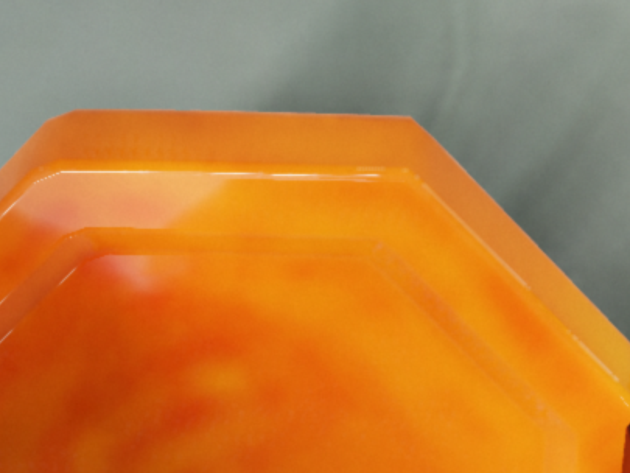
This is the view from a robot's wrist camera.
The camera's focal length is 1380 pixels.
1. distance from camera to the surface at <129, 164>?
(A) 3.5 inches (B) 7.5 inches
(A)
2. Depth-wise, the surface at <336, 450> or the surface at <545, 156>: which comes first?
(A) the surface at <545, 156> (B) the surface at <336, 450>
(B)
3. camera to the surface at <371, 375> distance pls
(A) 0.4 inches (B) 1.8 inches (C) 0.8 inches (D) 3.8 inches
(D)
4. What distance separates the surface at <243, 447> from the camera?
(A) 3.9 inches (B) 2.8 inches
(A)
5. How far is the surface at <311, 311> from where the picture was taken?
(A) 3.7 inches (B) 20.7 inches (C) 6.6 inches (D) 11.7 inches
(A)
6. What is the true 3D distance from the surface at <184, 448> to the surface at <129, 164>? Use inches.
0.9 inches
7. Depth reading at the surface at <184, 448>?
(A) 1.8 inches (B) 3.9 inches
(B)
